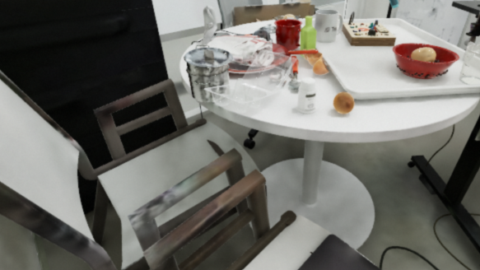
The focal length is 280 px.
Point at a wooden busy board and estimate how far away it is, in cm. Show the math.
Location: (379, 34)
Edge pixels: (343, 32), (391, 32)
Apparent size = 391 - 343 = 48 px
Actual size: about 17.0 cm
Distance = focal length * actual size / apparent size = 280 * 17.0 / 48 = 99.2 cm
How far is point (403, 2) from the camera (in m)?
2.46
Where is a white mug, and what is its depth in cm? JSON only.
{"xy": [323, 25], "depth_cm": 95.8}
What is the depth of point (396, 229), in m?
1.21
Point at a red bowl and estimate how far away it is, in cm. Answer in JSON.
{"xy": [404, 50], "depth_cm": 81.6}
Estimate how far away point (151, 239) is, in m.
0.61
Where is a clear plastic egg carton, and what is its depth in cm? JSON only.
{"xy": [258, 88], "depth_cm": 64.3}
